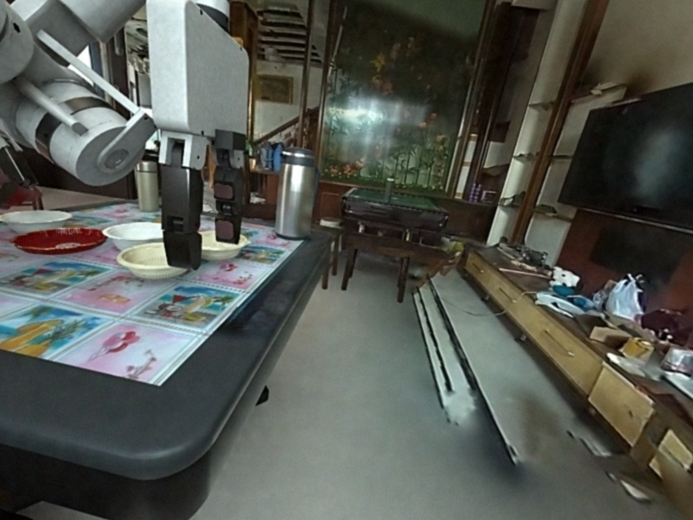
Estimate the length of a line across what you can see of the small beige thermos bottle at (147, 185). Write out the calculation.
Physical span ≈ 15.2 cm
Edge pixels: (146, 171), (149, 212)
Span in pixels = √((149 − 146)² + (212 − 171)²) = 41 px
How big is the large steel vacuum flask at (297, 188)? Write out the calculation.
Physical span ≈ 28.6 cm
Edge pixels: (294, 240), (300, 154)
Span in pixels = √((300 − 294)² + (240 − 154)²) = 86 px
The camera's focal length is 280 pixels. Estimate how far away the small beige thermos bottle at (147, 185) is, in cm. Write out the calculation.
Depth = focal length × physical span / span in pixels = 280 × 15.2 / 41 = 103.8 cm
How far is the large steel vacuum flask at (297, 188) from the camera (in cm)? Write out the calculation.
Depth = focal length × physical span / span in pixels = 280 × 28.6 / 86 = 93.1 cm
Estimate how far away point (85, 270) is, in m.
0.575
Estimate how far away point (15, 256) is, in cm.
59.1
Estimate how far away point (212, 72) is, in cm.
32.6
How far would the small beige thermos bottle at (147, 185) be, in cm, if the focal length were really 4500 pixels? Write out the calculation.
Depth = focal length × physical span / span in pixels = 4500 × 15.2 / 41 = 1668.3 cm
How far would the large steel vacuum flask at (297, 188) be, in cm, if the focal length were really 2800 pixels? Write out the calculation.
Depth = focal length × physical span / span in pixels = 2800 × 28.6 / 86 = 931.2 cm
